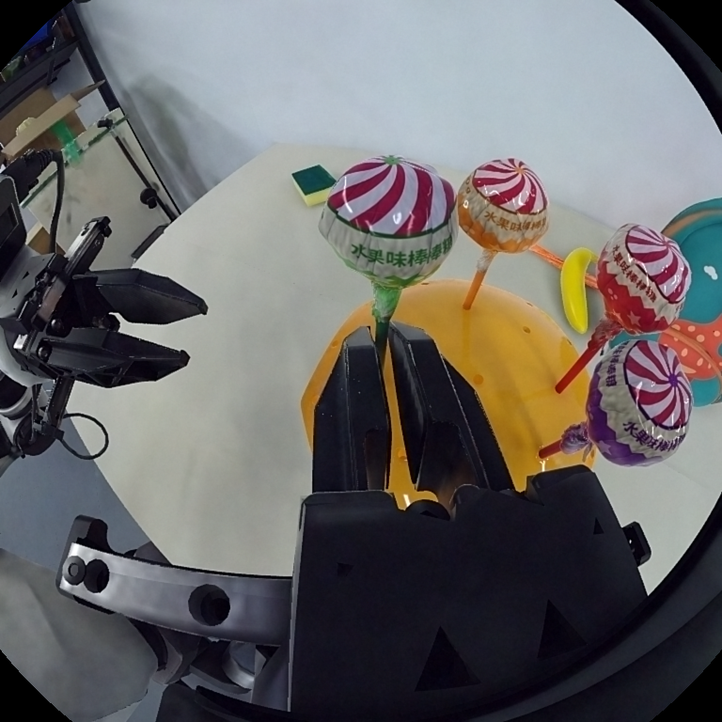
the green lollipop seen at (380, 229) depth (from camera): 5 cm
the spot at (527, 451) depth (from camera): 10 cm
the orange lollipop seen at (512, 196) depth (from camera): 6 cm
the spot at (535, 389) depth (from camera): 11 cm
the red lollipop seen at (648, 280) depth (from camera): 5 cm
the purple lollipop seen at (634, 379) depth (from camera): 4 cm
